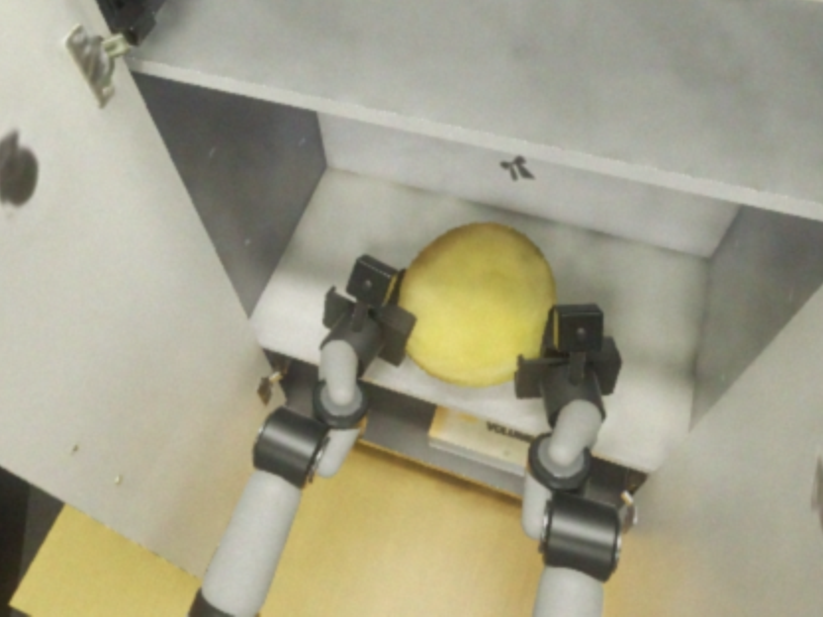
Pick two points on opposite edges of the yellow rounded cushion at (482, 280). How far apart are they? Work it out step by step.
Physical span ~ 19.1 cm
Edge pixels: (449, 382), (501, 225)
Apparent span = sqrt((501 - 449)**2 + (382 - 225)**2) = 165 px
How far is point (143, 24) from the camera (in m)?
0.491
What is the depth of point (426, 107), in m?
0.472
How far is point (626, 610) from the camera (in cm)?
74.7
